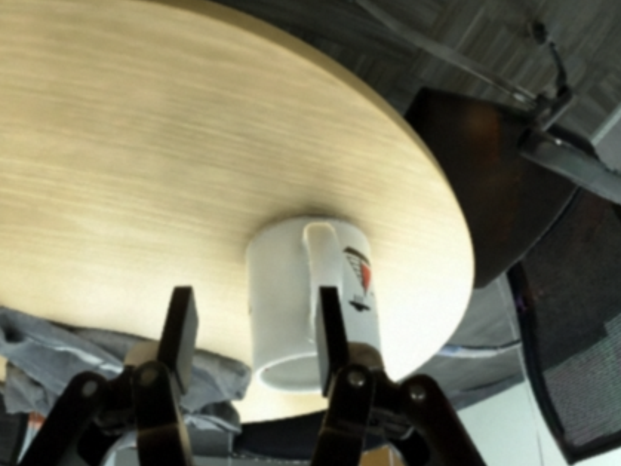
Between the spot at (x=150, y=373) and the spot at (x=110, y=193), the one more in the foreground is the spot at (x=150, y=373).
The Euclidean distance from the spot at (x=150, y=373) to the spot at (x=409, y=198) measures 22.0 cm.
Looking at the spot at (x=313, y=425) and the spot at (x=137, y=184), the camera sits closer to the spot at (x=137, y=184).
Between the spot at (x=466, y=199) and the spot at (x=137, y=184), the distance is 53.9 cm.
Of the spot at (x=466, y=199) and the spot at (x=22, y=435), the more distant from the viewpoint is the spot at (x=22, y=435).
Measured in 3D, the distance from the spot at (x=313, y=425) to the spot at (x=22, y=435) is 109.0 cm.
